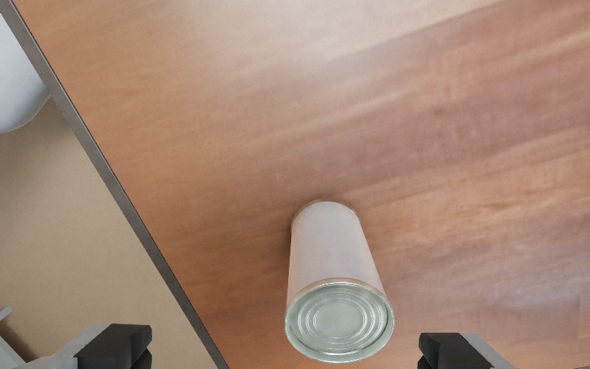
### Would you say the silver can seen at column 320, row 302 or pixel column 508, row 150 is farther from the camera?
The more distant is pixel column 508, row 150.

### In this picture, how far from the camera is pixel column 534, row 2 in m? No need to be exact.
Somewhere near 0.16 m.

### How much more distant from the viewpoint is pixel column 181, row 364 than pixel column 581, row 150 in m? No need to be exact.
by 1.18 m

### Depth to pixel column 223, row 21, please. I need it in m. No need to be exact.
It's roughly 0.17 m from the lens.

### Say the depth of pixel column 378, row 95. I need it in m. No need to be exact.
The camera is 0.18 m from pixel column 378, row 95.

